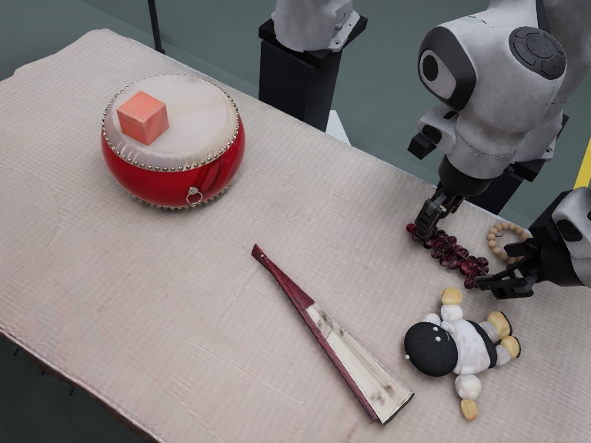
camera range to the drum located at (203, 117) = 791 millimeters
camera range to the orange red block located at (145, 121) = 707 millimeters
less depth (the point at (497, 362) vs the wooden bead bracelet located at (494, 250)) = the point at (497, 362)
